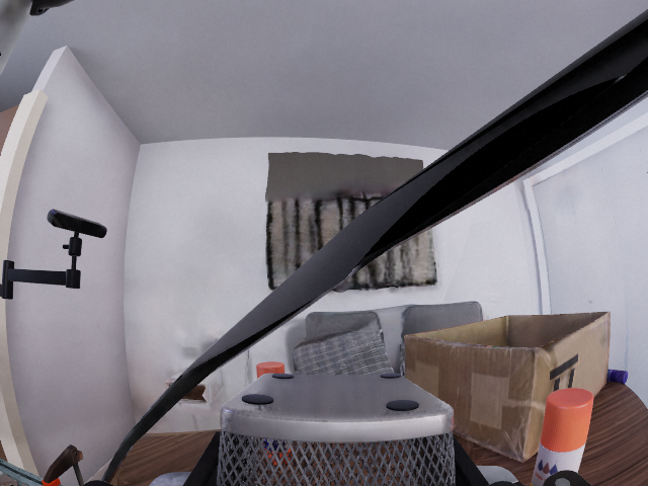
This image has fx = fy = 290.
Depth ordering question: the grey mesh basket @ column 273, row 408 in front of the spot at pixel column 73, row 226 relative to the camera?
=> Yes.
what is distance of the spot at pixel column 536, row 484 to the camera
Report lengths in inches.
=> 3.2 inches.
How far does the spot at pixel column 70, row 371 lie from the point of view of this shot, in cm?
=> 100.3 centimetres.
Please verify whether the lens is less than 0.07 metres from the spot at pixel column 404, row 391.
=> No.
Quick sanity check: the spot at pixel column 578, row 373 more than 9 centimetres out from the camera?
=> Yes.
